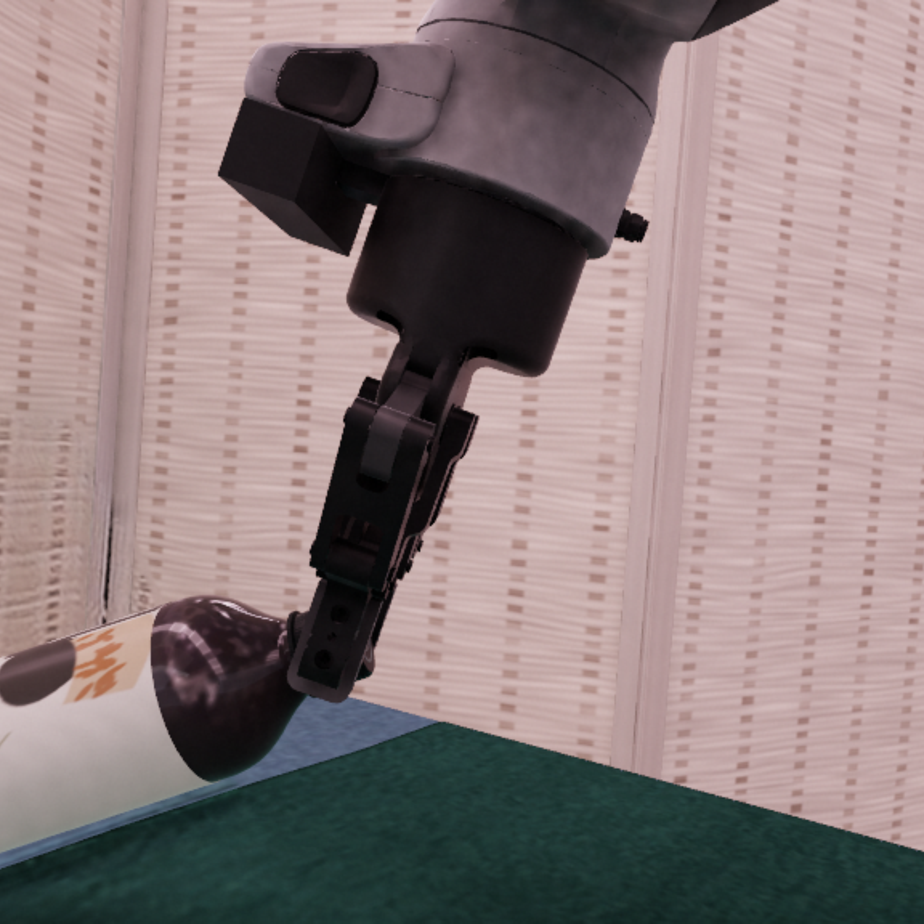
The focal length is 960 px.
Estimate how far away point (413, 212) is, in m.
0.305
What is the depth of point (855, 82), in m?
0.860
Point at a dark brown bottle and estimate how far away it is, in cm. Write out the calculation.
Position in the image: (153, 732)
Opposite edges: (22, 651), (79, 827)
Size in the image = sqrt((79 - 22)^2 + (827 - 651)^2) = 185 px
Real size: about 6.3 cm
Depth = focal length * real size / size in the image = 960 * 6.3 / 185 = 32.7 cm
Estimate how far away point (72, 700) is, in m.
0.312
